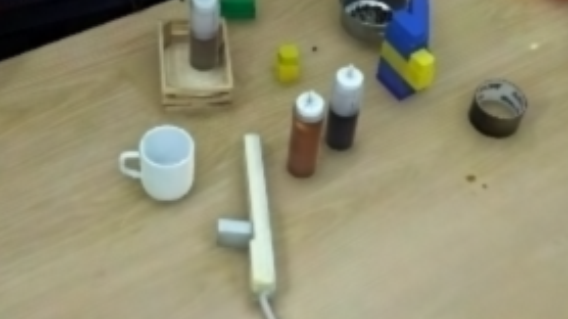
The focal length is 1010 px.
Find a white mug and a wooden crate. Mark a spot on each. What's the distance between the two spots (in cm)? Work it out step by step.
White mug: pixel (156, 152), depth: about 151.6 cm
Wooden crate: pixel (193, 86), depth: about 165.5 cm
Offset across the image: about 10.6 cm
Depth offset = 165.5 - 151.6 = 13.9 cm
Total distance = sqrt(offset across the image^2 + depth offset^2) = sqrt(10.6^2 + 13.9^2) = 17.5 cm
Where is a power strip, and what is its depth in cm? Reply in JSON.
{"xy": [256, 180], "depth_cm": 148.4}
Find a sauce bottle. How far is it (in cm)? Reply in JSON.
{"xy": [205, 35], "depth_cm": 161.3}
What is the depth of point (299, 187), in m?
1.548
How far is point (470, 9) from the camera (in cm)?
185.6
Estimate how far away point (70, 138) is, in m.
1.564
